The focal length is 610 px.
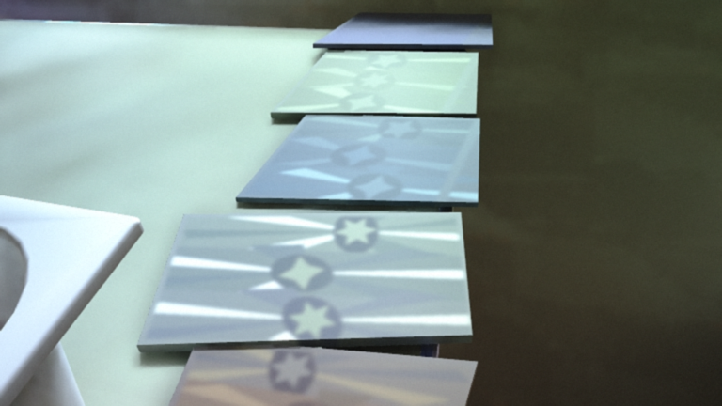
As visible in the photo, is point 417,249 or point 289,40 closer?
point 417,249

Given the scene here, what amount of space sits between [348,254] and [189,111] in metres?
0.160

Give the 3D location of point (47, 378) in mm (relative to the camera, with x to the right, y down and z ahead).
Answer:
(-62, 35, 120)

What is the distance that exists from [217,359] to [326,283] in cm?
5.2

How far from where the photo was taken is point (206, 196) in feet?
0.988

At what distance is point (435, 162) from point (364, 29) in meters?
0.155

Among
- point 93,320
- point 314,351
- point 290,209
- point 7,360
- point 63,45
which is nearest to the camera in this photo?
point 7,360

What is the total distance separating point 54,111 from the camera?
36.9 centimetres

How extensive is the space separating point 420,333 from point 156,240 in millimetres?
132

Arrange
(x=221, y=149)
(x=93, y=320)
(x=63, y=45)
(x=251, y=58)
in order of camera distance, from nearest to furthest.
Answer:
(x=93, y=320) < (x=221, y=149) < (x=251, y=58) < (x=63, y=45)

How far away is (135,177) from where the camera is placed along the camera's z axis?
0.316 m

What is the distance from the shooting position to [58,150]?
13.30 inches

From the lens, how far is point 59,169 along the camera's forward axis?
0.325 metres

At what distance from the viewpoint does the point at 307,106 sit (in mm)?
348

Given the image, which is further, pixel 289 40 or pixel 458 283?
pixel 289 40

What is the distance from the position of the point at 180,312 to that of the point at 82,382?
42 mm

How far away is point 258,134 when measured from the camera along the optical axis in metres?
0.339

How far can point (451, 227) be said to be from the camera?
0.267 meters

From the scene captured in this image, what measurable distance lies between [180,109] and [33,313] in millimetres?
272

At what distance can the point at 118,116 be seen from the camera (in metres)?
0.361

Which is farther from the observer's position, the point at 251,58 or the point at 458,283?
the point at 251,58

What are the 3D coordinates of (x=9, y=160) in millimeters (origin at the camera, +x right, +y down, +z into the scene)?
(-193, -23, 334)

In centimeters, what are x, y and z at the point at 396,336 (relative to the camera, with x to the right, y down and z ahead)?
(1.3, 5.0, 22.6)
